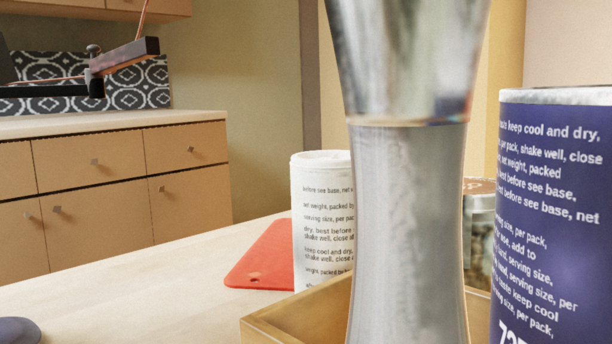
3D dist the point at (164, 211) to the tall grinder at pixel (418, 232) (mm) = 2086
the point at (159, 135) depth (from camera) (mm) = 2075
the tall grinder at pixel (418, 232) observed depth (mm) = 163
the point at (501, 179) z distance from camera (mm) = 136
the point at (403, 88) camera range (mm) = 151
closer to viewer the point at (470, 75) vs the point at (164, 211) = point at (470, 75)
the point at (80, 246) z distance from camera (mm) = 1890
